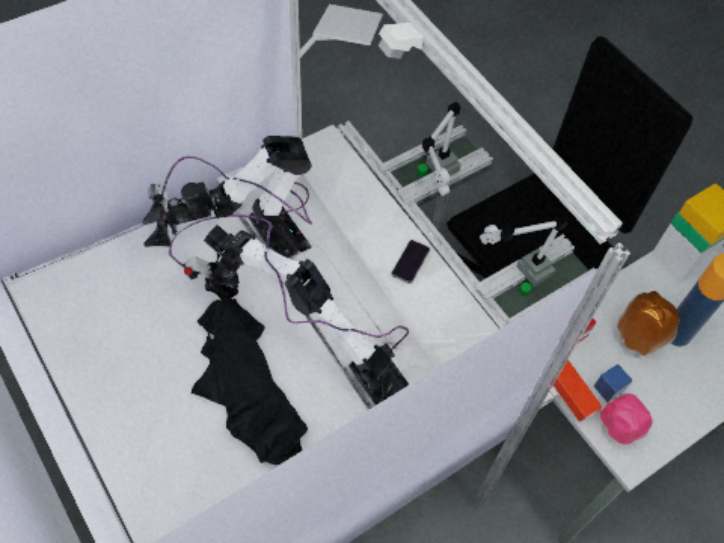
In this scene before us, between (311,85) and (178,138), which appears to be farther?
(311,85)

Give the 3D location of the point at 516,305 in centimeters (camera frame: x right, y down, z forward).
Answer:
(47.8, 10.5, 254.3)

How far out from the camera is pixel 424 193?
2.719 metres

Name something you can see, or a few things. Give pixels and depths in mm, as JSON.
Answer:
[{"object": "blue cube", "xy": [605, 383], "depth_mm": 2345}, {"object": "orange-red block", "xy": [570, 394], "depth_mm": 2335}, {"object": "phone", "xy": [408, 267], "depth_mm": 2572}]

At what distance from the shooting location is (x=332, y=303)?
220.6 centimetres

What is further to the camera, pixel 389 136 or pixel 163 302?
pixel 389 136

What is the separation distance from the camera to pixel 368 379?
2.242 meters

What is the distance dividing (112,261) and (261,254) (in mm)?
613

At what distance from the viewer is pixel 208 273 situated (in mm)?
2359

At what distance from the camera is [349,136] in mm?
2856

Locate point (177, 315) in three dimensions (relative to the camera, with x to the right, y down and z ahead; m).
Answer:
(-0.551, 0.133, 2.468)

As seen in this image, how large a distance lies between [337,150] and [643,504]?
1.694m

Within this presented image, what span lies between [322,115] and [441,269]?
1591 mm

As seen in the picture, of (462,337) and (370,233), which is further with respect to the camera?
(370,233)

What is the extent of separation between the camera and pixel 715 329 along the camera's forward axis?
8.312 ft

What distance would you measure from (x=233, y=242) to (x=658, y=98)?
1.345 meters

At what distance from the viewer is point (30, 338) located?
2425 mm

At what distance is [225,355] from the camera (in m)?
2.394
